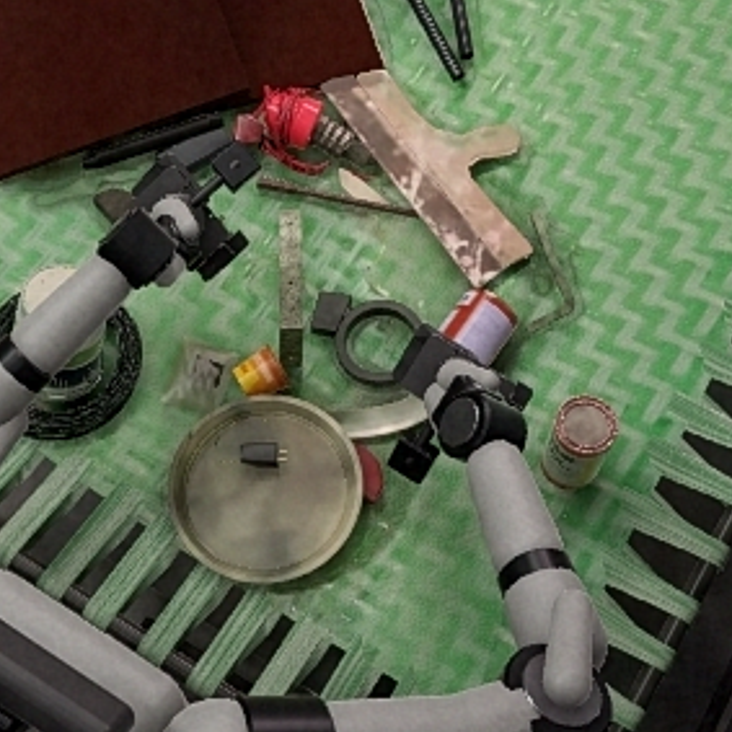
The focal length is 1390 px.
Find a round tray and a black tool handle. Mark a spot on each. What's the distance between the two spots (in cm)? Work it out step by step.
Round tray: at (208, 500), depth ≈ 158.5 cm
Black tool handle: at (104, 161), depth ≈ 172.0 cm
Difference across the image ≈ 42.8 cm
Depth difference = 172.0 - 158.5 = 13.5 cm
Straight-line distance = √(difference across the image² + depth difference²) = √(42.8² + 13.5²) = 44.9 cm
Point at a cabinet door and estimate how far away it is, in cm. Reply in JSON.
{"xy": [63, 19], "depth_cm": 174.2}
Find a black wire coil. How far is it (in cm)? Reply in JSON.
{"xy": [50, 425], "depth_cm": 158.1}
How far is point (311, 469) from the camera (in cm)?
159.5
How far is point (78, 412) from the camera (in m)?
1.60
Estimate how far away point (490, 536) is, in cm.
117.1
